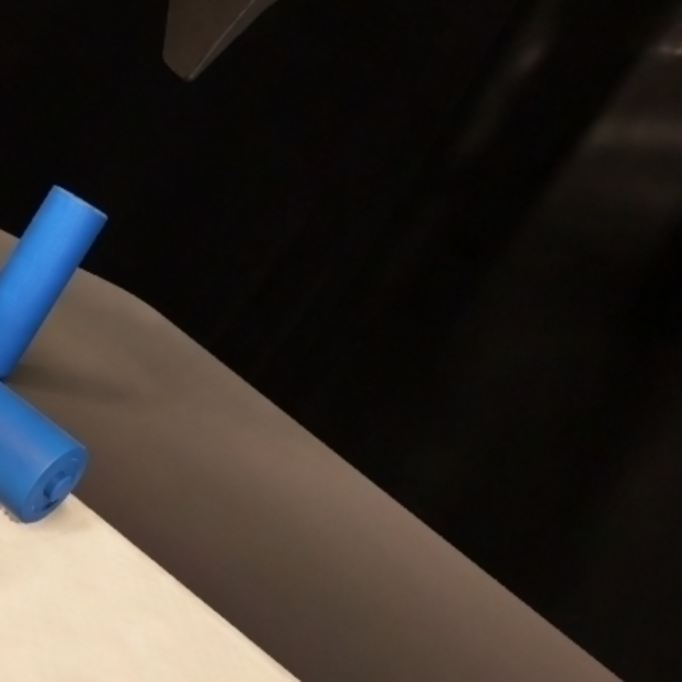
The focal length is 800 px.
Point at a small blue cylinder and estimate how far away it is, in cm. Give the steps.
Pixel: (7, 336)
Edge pixels: (3, 266), (56, 299)
Size in the image = sqrt((56 - 3)^2 + (299 - 266)^2) = 62 px
Real size ≈ 1.5 cm
Depth = focal length * real size / size in the image = 800 * 1.5 / 62 = 19.4 cm
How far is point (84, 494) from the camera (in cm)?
16.8
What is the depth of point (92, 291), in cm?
44.1
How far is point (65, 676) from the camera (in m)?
0.094
